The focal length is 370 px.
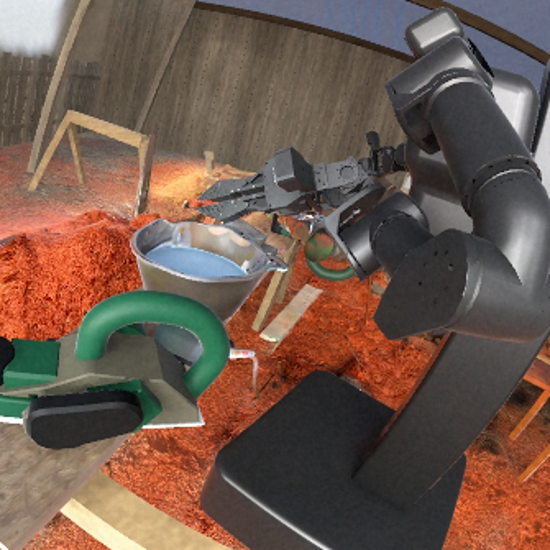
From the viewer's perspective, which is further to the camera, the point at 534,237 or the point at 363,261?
the point at 363,261

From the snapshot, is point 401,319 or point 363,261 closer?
point 401,319

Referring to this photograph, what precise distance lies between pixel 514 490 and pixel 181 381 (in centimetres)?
170.0

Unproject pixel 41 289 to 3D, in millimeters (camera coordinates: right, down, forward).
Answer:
(-719, 66, 1009)

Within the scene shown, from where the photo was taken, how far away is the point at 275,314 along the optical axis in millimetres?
2098

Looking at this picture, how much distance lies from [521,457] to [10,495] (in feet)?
6.687

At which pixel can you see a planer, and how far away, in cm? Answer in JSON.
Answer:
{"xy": [119, 362], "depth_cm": 35.3}

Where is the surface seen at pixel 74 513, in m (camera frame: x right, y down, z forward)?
(-0.220, 0.290, 0.335)

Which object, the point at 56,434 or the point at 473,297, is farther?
the point at 56,434

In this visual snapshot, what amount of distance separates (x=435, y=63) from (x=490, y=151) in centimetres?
18.9

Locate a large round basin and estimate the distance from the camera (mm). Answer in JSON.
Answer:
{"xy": [233, 260], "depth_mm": 732}

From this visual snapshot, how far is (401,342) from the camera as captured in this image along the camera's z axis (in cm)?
213.1

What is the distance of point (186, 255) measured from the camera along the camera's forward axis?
0.703 meters

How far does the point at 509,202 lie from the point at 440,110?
6.11 inches

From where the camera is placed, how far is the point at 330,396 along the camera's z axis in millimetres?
1129

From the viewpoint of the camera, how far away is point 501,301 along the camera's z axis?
0.788 feet

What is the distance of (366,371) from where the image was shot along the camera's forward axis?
1.702 meters

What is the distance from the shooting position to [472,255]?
0.236 meters

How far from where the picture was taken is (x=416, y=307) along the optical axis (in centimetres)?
28.6
